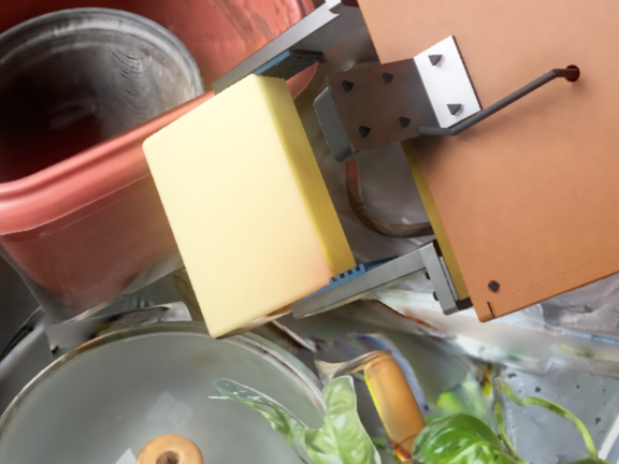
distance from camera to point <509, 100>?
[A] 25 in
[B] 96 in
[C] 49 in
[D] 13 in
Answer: D
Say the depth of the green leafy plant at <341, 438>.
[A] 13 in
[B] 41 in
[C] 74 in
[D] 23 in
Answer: D
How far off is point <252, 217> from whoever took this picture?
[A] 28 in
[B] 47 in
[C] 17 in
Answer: C
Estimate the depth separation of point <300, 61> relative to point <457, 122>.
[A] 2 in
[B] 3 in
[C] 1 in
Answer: B
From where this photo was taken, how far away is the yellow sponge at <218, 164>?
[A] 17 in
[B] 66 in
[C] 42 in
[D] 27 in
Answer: A
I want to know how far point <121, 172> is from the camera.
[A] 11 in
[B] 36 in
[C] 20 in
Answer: C
